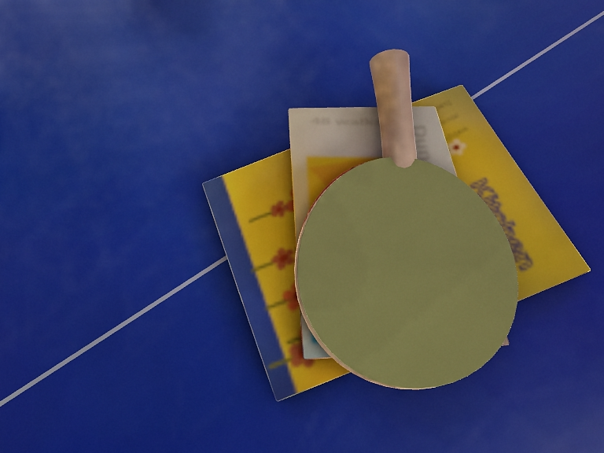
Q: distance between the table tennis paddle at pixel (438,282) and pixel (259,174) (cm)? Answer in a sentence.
That's roughly 16.4 cm.
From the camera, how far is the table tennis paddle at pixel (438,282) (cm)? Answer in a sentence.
The camera is 16.8 cm from the table tennis paddle at pixel (438,282).
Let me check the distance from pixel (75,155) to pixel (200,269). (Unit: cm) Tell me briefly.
About 17.8 cm.
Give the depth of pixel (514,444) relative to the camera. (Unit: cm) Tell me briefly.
18.7 cm.
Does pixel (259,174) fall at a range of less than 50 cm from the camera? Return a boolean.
True
